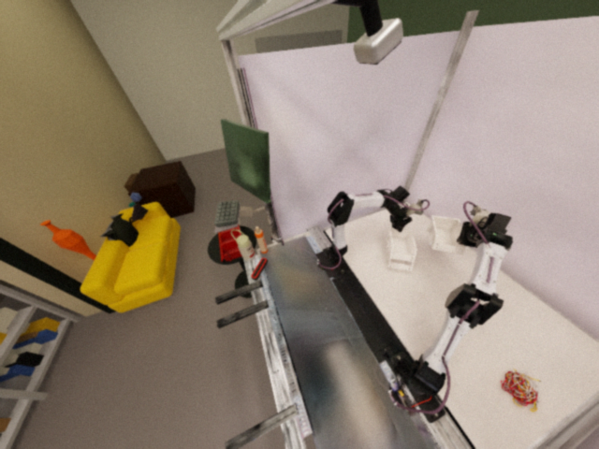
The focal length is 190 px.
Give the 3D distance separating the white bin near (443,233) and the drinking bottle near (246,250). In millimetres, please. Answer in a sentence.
Taking depth into account, the white bin near (443,233) and the drinking bottle near (246,250) are 1056 mm apart.
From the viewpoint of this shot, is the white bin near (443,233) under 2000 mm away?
yes
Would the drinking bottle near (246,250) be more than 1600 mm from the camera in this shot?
no
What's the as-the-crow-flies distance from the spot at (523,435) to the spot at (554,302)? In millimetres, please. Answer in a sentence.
The segment joining the spot at (523,435) and the spot at (554,302) has a length of 628 mm.
